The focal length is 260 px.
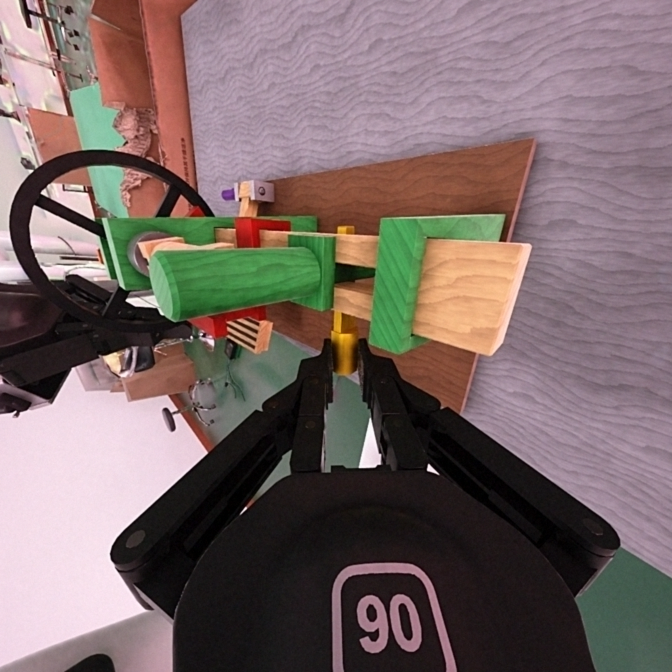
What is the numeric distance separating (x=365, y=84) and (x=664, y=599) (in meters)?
1.532

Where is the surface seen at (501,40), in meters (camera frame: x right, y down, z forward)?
(0.090, -0.161, 0.141)

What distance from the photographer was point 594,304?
0.141 metres

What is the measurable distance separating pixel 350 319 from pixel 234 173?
312 millimetres

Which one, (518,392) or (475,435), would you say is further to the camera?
(518,392)

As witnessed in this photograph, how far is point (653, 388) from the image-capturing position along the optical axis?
0.440 feet

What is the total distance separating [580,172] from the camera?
0.133 m

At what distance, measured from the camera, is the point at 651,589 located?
0.811m

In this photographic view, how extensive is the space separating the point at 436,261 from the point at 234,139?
1.182 ft

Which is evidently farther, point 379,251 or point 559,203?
point 559,203

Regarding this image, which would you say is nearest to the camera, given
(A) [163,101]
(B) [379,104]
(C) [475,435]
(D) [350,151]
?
(C) [475,435]

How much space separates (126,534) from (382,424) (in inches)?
3.09

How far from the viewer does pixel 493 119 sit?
0.495 feet

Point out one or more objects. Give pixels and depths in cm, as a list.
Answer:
- machine bed [480, 278]: 7.8 cm
- green post [283, 278]: 9.9 cm
- flywheel [44, 172]: 13.7 cm

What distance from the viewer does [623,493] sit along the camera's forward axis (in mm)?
153

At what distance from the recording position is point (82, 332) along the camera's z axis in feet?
0.711

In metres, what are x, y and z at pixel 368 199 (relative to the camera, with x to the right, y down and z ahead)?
(0.026, -0.109, 0.206)

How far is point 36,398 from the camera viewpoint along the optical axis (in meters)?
0.258
